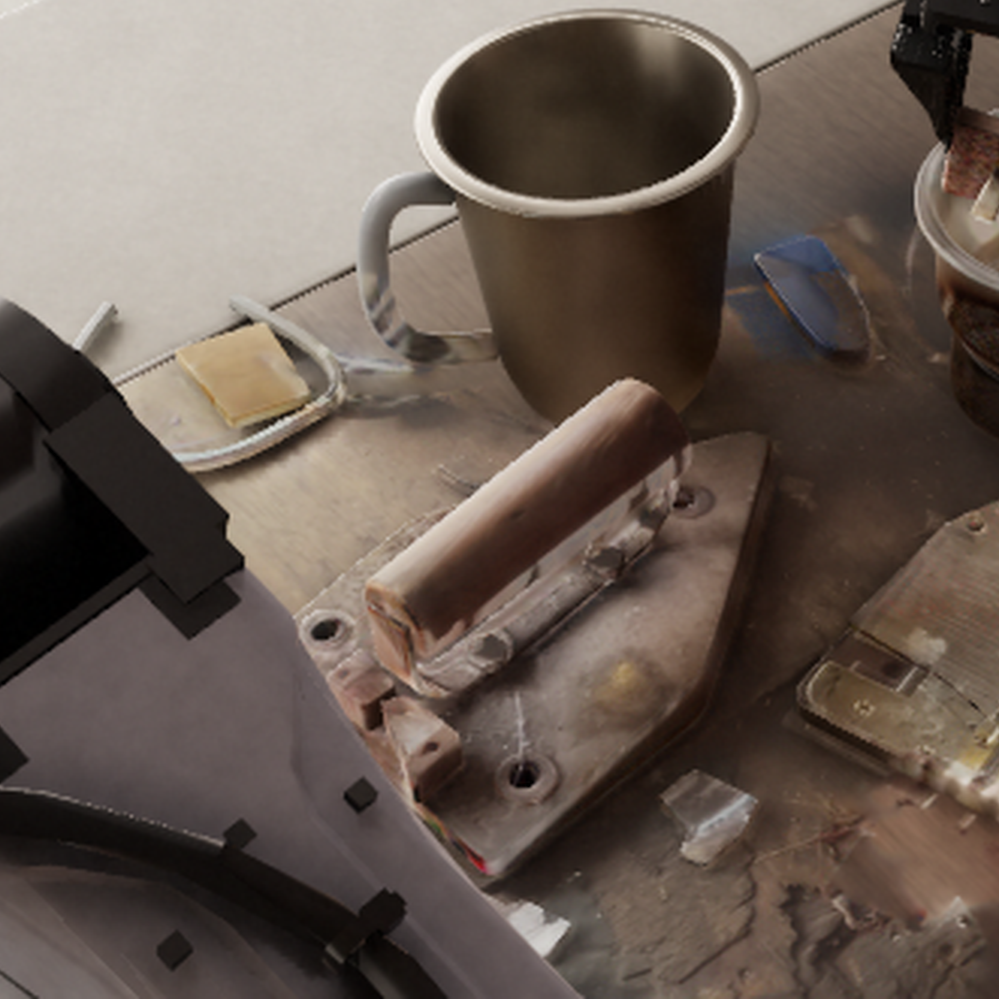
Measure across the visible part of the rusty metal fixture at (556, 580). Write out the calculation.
Real size ≈ 12.5 cm
Opposite edges: (483, 488), (678, 735)
Apparent size = √((678 − 483)² + (735 − 488)²) = 315 px
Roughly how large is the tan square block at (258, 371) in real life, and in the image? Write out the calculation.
Real size ≈ 4.1 cm
Opposite edges: (202, 390), (289, 361)
Apparent size = √((289 − 202)² + (390 − 361)²) = 92 px
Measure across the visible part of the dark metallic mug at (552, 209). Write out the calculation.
Real size ≈ 17.0 cm
Opposite edges: (519, 395), (588, 9)
Apparent size = √((588 − 519)² + (395 − 9)²) = 392 px
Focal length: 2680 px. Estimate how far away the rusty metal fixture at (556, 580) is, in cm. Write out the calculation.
Depth = focal length × real size / apparent size = 2680 × 12.5 / 315 = 106.3 cm
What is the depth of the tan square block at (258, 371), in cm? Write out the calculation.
Depth = focal length × real size / apparent size = 2680 × 4.1 / 92 = 119.4 cm
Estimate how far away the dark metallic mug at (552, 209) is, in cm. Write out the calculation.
Depth = focal length × real size / apparent size = 2680 × 17.0 / 392 = 116.2 cm
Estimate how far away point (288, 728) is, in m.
0.37
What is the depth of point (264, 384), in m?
1.21
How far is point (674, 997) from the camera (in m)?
0.96
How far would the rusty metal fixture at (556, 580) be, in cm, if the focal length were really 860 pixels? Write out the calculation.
Depth = focal length × real size / apparent size = 860 × 12.5 / 315 = 34.1 cm
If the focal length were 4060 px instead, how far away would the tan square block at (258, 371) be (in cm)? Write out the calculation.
Depth = focal length × real size / apparent size = 4060 × 4.1 / 92 = 180.9 cm
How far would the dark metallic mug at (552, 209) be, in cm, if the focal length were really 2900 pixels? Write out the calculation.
Depth = focal length × real size / apparent size = 2900 × 17.0 / 392 = 125.8 cm
